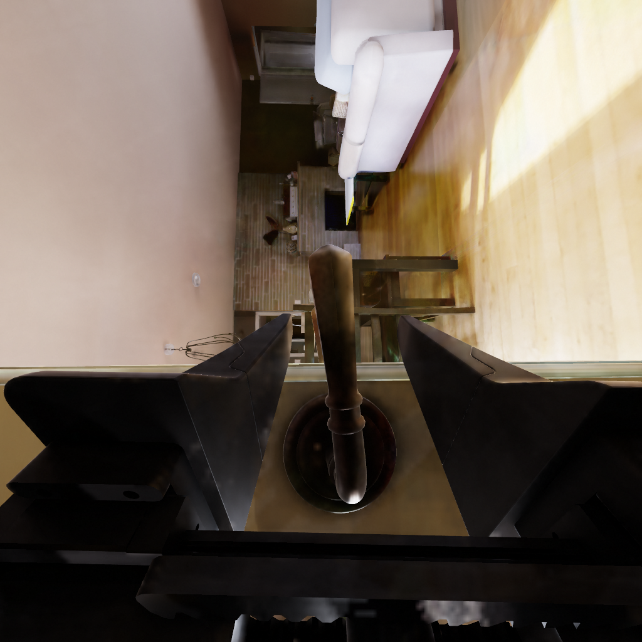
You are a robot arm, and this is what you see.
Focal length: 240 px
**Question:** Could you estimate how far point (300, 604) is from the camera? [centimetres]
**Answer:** 2.7 cm.

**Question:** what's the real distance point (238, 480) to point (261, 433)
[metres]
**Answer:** 0.015 m.

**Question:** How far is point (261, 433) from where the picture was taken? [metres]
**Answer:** 0.075 m.

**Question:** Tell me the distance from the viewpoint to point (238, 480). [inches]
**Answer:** 2.4 in.

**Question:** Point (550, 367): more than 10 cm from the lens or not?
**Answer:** Yes.

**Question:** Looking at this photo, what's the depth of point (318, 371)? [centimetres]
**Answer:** 15.8 cm.

